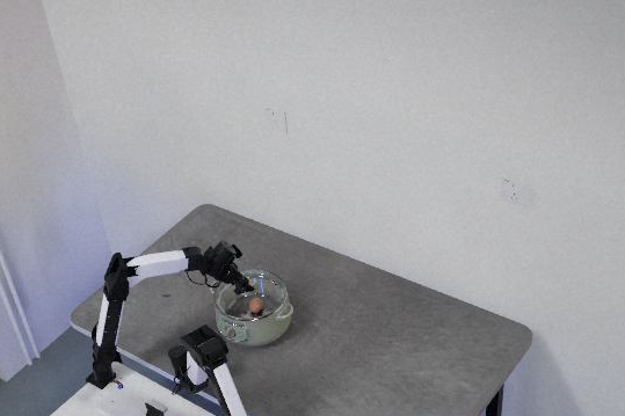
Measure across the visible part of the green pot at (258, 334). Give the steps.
Actual span ~ 24.1 cm
Opposite edges: (218, 329), (290, 315)
Span in pixels = sqrt((290 - 218)**2 + (329 - 315)**2) = 73 px
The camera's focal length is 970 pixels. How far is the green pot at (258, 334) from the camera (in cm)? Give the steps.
Distance = focal length * actual span / span in pixels = 970 * 24.1 / 73 = 320.2 cm
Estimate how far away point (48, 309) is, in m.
4.317
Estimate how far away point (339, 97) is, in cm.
298.3
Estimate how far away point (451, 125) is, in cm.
276.3
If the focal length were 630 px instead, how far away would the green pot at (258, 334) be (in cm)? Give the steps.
Distance = focal length * actual span / span in pixels = 630 * 24.1 / 73 = 208.0 cm
